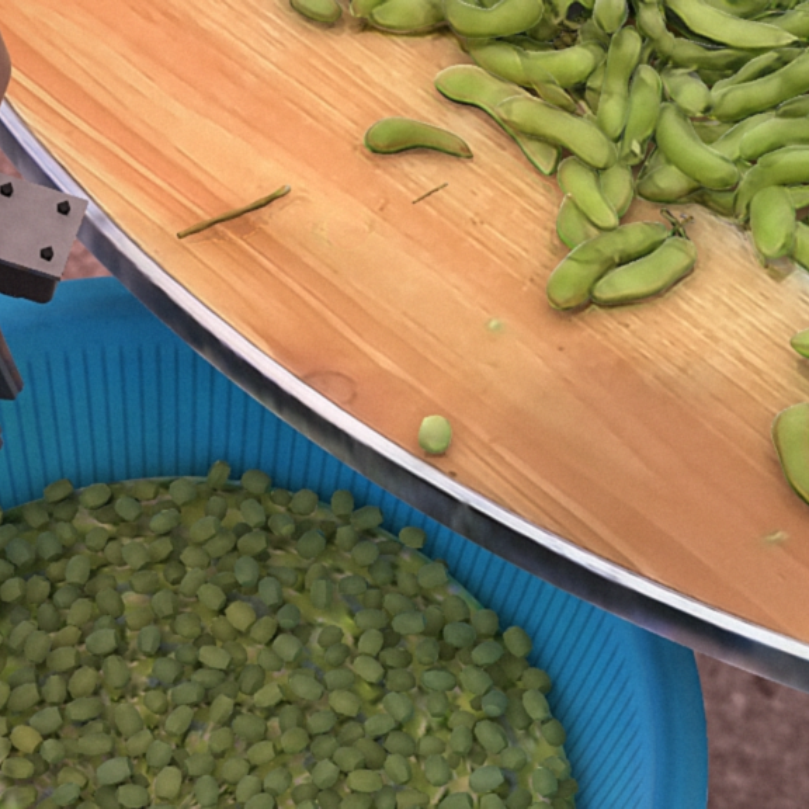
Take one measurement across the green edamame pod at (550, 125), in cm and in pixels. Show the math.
Real size ≈ 4.6 cm
Edges: (501, 101), (617, 157)
Apparent size = √((617 − 501)² + (157 − 101)²) = 129 px
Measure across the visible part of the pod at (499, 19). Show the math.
Real size ≈ 3.3 cm
Edges: (446, 19), (538, 19)
Apparent size = 538 − 446 = 92 px
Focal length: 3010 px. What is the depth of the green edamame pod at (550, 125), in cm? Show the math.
Distance from the camera = focal length × real size / apparent size = 3010 × 4.6 / 129 = 107.3 cm
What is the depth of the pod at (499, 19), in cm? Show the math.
Distance from the camera = focal length × real size / apparent size = 3010 × 3.3 / 92 = 108.0 cm
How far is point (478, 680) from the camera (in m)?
1.222
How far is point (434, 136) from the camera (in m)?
1.044
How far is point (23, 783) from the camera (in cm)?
121.2
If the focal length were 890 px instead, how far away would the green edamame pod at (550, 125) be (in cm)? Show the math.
Distance from the camera = focal length × real size / apparent size = 890 × 4.6 / 129 = 31.7 cm
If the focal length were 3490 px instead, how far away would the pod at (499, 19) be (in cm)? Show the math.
Distance from the camera = focal length × real size / apparent size = 3490 × 3.3 / 92 = 125.2 cm
